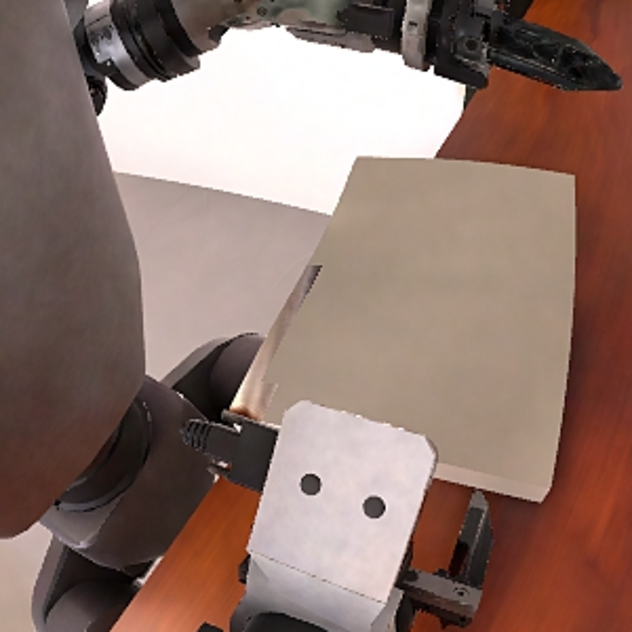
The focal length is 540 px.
Which has the larger depth value, the surface at x=239, y=361 or the surface at x=369, y=468? Format: JSON
Answer:
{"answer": "surface at x=239, y=361"}
So how far is the surface at x=369, y=468 from the surface at x=342, y=392 (cm)? Format: JSON
Answer:
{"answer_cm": 13.9}
Along the viewing direction, how far away is the surface at x=74, y=321 (cm)? Format: JSON
Answer:
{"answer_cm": 19.9}
please estimate depth for the surface at x=453, y=268
Answer in cm. Format: JSON
Answer:
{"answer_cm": 32.1}
